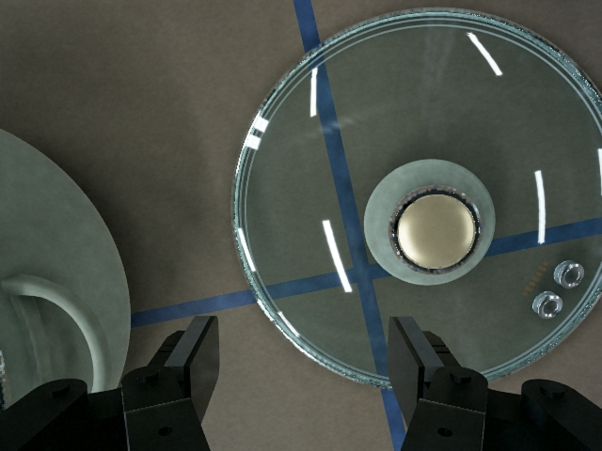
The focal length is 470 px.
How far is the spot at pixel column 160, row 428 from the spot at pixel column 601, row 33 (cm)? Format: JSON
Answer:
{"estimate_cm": 30}
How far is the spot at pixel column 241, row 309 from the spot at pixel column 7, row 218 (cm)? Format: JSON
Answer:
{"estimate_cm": 15}
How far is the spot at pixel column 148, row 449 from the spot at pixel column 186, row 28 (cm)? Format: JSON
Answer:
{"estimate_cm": 27}
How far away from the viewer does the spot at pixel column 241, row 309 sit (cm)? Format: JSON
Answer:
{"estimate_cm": 32}
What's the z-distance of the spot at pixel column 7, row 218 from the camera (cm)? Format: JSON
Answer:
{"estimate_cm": 22}
